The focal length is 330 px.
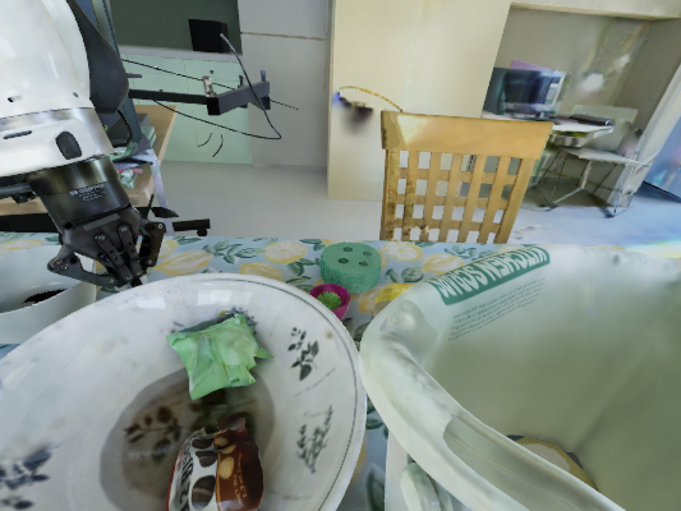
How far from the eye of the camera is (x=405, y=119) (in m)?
0.785

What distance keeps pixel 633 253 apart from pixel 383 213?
2.084 ft

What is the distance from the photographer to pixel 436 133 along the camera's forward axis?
0.810 metres

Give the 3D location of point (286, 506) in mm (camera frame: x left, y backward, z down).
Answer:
(40, -246, 188)

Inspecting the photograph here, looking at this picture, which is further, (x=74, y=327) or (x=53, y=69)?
(x=74, y=327)

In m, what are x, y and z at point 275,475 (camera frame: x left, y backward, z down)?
(0.055, -0.277, 0.187)

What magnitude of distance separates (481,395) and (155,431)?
299 mm

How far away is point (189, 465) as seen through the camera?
0.259 meters

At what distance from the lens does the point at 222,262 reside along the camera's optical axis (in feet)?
1.856

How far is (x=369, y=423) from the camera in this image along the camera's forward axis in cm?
33.7

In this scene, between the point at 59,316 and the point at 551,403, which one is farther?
the point at 59,316

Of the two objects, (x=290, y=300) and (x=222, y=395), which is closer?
(x=222, y=395)

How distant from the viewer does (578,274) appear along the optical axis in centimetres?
23.8

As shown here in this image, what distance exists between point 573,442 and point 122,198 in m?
0.527

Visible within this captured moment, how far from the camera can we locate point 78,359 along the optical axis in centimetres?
34.3

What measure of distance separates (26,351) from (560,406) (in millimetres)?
506

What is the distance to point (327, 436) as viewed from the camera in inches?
11.16

